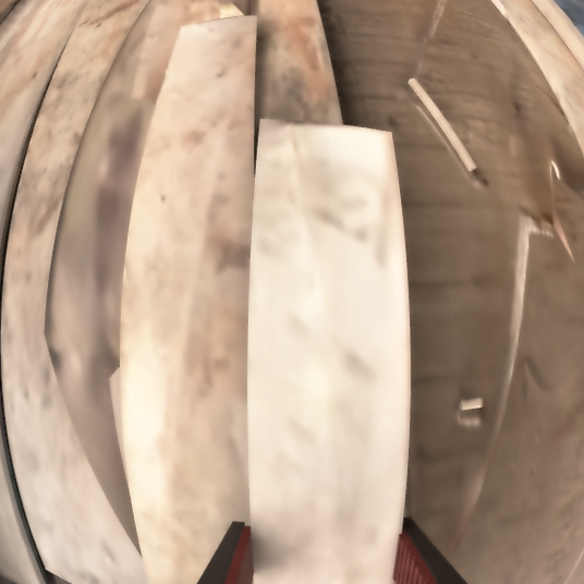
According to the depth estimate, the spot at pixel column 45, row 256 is 6 inches from the camera.
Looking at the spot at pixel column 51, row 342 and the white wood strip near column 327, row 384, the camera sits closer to the white wood strip near column 327, row 384.
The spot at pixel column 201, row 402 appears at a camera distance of 5 inches.
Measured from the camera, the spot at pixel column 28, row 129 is 6 inches away.
